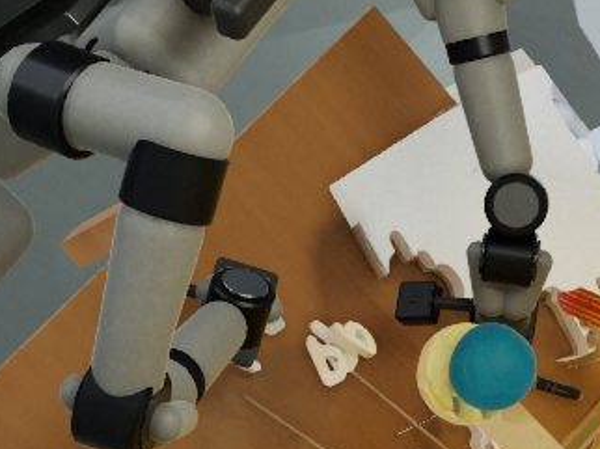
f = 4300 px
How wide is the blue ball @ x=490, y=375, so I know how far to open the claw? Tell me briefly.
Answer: Best guess: 0.08 m.
